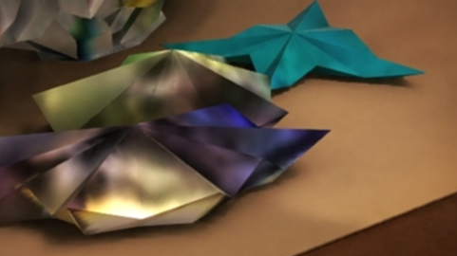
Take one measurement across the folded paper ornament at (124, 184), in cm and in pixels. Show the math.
Actual size ≈ 2.4 cm
Opposite edges: (116, 126), (131, 227)
Size in pixels = √((131 − 116)² + (227 − 126)²) = 102 px
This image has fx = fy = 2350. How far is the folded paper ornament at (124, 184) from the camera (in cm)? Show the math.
Depth = focal length × actual size ÷ size in pixels = 2350 × 2.4 ÷ 102 = 55.3 cm
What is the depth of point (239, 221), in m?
0.555
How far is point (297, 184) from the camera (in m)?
0.570
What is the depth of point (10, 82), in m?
0.609
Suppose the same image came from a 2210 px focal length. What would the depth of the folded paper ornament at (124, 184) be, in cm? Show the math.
Depth = focal length × actual size ÷ size in pixels = 2210 × 2.4 ÷ 102 = 52.0 cm
